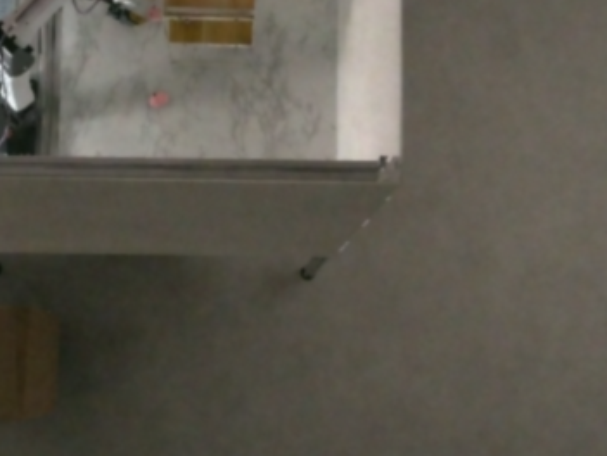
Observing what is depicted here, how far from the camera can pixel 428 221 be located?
320.9 centimetres

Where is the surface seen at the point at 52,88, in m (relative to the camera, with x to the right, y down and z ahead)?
(-0.644, -0.358, 2.413)

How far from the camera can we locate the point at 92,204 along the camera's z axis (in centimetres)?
163.6

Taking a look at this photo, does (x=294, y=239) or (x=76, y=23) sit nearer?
(x=294, y=239)

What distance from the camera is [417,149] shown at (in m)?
3.241

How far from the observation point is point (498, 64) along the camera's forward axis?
129.93 inches

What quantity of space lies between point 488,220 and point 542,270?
245 millimetres

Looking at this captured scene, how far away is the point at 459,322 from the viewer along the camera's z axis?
3170mm

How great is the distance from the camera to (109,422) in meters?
3.049

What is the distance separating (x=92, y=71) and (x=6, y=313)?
2.289ft

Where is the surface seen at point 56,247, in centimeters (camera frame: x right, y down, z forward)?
(-60.7, 4.8, 229.3)

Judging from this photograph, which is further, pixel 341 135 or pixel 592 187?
pixel 592 187

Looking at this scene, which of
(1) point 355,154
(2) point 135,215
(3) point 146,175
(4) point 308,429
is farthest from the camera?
(4) point 308,429

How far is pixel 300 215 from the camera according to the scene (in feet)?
5.722

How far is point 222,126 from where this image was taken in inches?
94.55

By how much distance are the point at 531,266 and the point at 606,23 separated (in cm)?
89.1

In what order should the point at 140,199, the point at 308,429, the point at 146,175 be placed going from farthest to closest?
the point at 308,429 → the point at 140,199 → the point at 146,175

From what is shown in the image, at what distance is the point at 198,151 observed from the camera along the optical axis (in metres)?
2.389

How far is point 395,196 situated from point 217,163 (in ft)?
6.048

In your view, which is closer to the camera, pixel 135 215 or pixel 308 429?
pixel 135 215

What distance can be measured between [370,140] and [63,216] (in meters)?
0.598

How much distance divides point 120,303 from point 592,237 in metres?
1.600

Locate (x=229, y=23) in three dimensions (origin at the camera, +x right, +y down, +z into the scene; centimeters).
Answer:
(-17.8, -48.9, 227.2)
